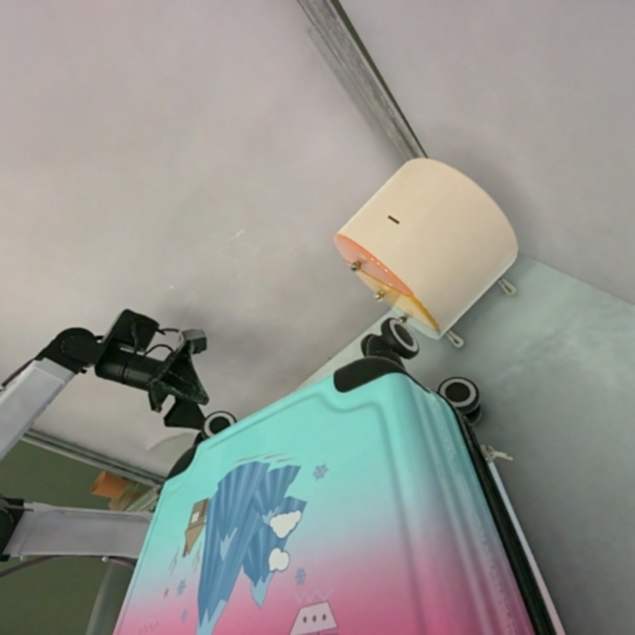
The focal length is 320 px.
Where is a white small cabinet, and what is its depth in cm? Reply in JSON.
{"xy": [427, 246], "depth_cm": 43.1}
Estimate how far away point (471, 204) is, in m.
0.428
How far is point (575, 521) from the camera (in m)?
0.335
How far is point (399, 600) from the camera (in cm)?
18.9
